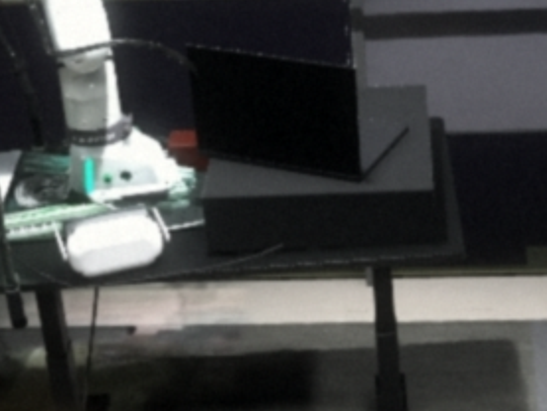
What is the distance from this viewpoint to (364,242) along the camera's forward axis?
3215 mm

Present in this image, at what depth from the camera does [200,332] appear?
4404 mm

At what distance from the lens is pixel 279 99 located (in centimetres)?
318.7

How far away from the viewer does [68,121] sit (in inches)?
132.33

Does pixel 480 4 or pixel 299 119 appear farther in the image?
pixel 480 4

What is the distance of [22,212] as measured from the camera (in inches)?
133.10

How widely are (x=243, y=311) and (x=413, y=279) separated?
47.1cm

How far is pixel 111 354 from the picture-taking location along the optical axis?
14.266 ft

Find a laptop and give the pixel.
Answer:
[324,121]

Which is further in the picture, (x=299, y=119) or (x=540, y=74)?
(x=540, y=74)

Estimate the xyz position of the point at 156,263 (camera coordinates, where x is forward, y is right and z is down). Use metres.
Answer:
(3.247, -0.224, 0.112)

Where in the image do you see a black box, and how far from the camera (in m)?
[239,212], 3.198 m

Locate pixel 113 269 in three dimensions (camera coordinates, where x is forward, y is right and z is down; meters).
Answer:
(3.213, -0.305, 0.122)

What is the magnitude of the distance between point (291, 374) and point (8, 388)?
71.2 cm

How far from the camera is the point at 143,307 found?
4532mm

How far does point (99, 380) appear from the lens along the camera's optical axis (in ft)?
13.944

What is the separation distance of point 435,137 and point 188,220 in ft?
1.968

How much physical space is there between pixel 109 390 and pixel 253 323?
17.38 inches
